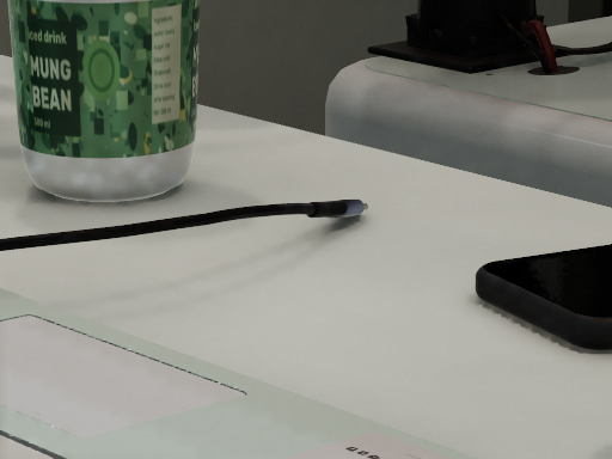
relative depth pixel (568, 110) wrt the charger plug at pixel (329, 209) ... 9.5 in.
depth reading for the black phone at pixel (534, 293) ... 32.1 in.
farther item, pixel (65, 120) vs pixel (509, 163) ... Pixel (509, 163).
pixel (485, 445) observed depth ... 27.7 in.
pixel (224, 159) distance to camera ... 41.5 in.
